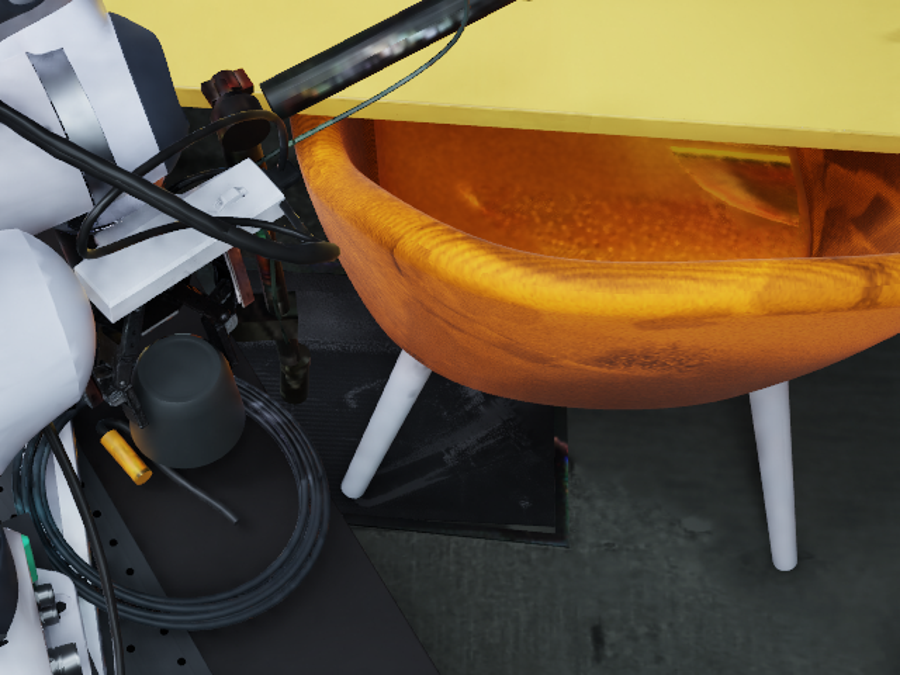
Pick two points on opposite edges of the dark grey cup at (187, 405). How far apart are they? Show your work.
Physical size ≈ 9.5 cm
Edges: (187, 333), (187, 468)
Size in pixels = 468 - 333 = 135 px
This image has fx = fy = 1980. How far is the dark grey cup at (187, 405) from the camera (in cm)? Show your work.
Depth = focal length × physical size / size in pixels = 1980 × 9.5 / 135 = 139.3 cm
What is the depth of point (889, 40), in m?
1.675
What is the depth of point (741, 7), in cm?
168.0
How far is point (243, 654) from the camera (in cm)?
135.2
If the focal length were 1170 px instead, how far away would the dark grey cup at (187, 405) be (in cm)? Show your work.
Depth = focal length × physical size / size in pixels = 1170 × 9.5 / 135 = 82.3 cm
